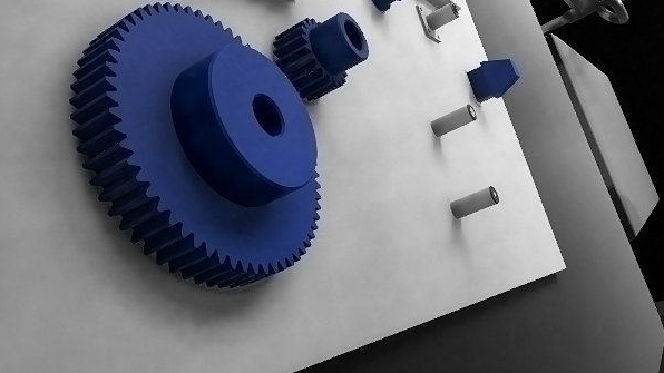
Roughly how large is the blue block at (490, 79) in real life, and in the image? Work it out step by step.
Physical span ≈ 2.7 cm
Opposite edges: (471, 86), (517, 70)
Span in pixels = sqrt((517 - 471)^2 + (86 - 70)^2) = 49 px
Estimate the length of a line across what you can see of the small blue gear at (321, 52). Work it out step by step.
Physical span ≈ 2.2 cm
Opposite edges: (303, 20), (341, 85)
Span in pixels = sqrt((341 - 303)^2 + (85 - 20)^2) = 75 px
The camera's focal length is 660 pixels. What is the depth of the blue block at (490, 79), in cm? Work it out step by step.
Depth = focal length * physical span / span in pixels = 660 * 2.7 / 49 = 36.4 cm
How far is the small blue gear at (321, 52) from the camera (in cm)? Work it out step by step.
Depth = focal length * physical span / span in pixels = 660 * 2.2 / 75 = 19.4 cm
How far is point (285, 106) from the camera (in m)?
0.144
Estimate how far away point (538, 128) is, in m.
0.526
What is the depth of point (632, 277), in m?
0.654
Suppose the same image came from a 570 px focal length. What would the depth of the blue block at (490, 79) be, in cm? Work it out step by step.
Depth = focal length * physical span / span in pixels = 570 * 2.7 / 49 = 31.4 cm
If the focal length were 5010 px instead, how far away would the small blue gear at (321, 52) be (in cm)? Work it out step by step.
Depth = focal length * physical span / span in pixels = 5010 * 2.2 / 75 = 147.0 cm
